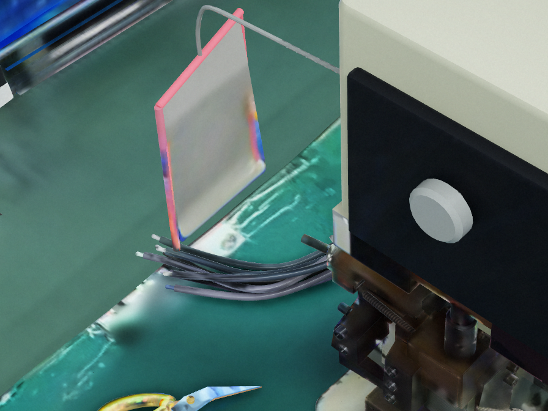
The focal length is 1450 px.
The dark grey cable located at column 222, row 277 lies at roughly 149 centimeters from the camera.
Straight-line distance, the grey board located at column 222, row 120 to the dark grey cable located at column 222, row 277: 22 centimeters.
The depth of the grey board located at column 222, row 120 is 133 centimeters.
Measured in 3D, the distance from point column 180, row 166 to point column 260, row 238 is 28 centimeters.
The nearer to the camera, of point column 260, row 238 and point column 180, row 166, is point column 180, row 166.
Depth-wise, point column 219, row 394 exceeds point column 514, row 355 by 30 centimeters.
